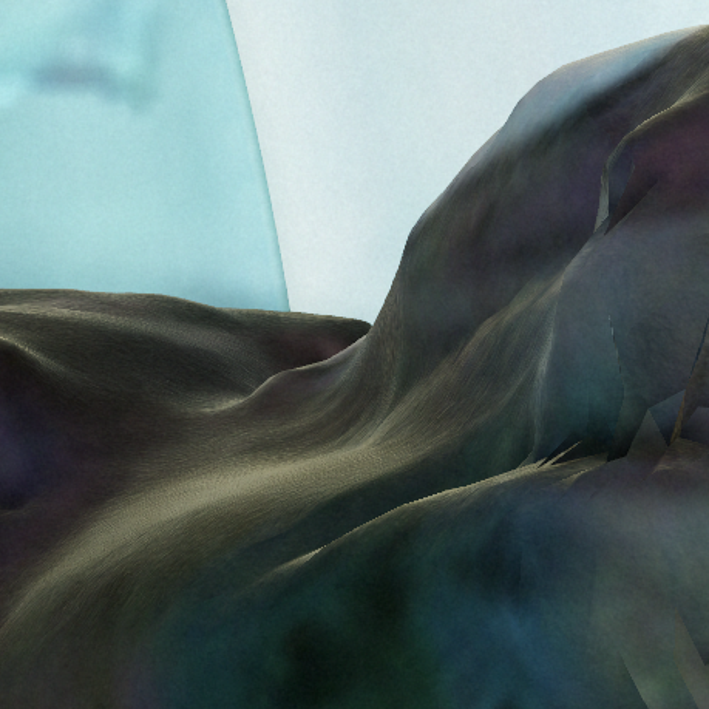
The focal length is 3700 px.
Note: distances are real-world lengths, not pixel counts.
direct distance the spot at x=267, y=31–the spot at x=311, y=542: 377 mm
the spot at x=178, y=584 vs the spot at x=267, y=31 closest: The spot at x=178, y=584
the spot at x=311, y=542 distance to camera: 648 mm
deeper of the spot at x=590, y=607 and the spot at x=81, y=25: The spot at x=81, y=25
camera range to the spot at x=295, y=655: 628 mm
